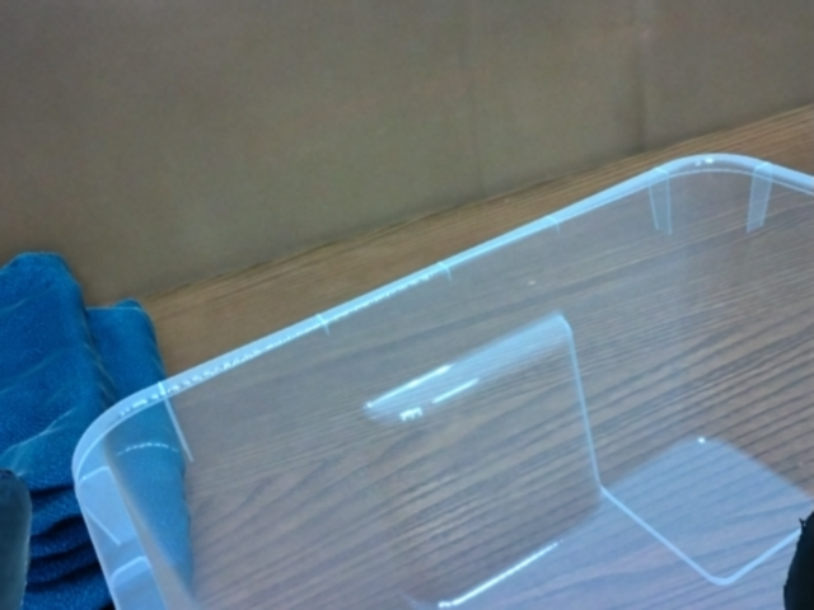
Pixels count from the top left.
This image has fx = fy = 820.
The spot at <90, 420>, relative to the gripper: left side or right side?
left
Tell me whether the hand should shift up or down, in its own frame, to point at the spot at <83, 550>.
down
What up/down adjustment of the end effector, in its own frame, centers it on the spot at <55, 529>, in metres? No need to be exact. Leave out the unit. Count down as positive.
0.18
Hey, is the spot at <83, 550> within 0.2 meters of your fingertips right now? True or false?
false
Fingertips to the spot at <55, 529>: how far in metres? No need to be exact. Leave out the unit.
0.29
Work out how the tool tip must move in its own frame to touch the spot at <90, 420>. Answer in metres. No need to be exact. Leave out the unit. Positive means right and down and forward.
(-0.16, 0.17, 0.25)
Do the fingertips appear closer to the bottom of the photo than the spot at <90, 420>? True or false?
true
